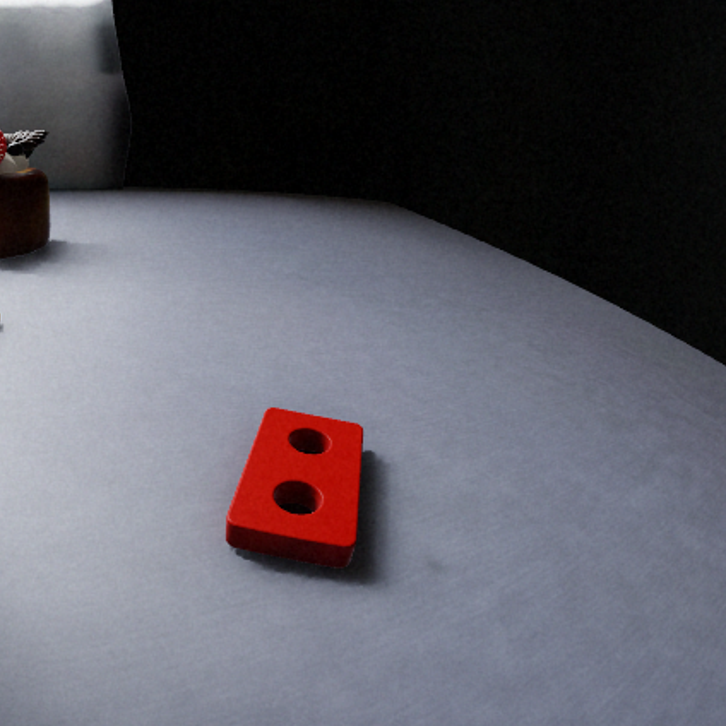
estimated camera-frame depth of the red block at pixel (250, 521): 9.0 centimetres.
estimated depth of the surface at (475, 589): 9.3 centimetres.
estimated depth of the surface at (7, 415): 10.6 centimetres.
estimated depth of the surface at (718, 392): 21.6 centimetres.
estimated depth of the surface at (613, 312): 30.8 centimetres.
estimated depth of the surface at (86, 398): 12.2 centimetres.
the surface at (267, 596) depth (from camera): 8.3 centimetres.
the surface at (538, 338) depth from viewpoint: 23.2 centimetres.
